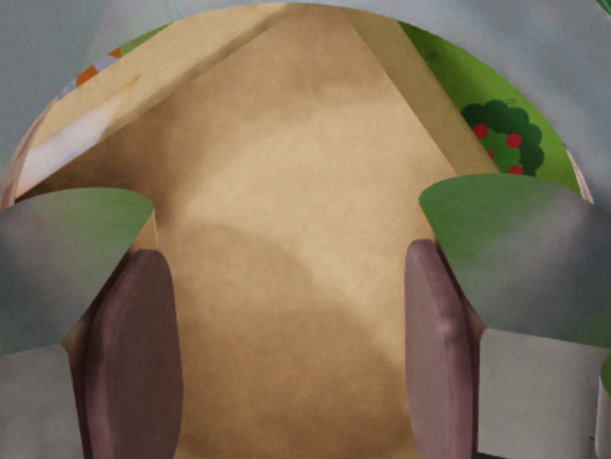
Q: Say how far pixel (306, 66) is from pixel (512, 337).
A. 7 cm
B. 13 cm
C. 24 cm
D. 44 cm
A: A
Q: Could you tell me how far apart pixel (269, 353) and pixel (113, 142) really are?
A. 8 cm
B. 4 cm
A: B
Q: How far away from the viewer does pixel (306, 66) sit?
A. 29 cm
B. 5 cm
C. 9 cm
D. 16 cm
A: D
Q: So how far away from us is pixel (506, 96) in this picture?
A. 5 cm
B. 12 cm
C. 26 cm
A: C
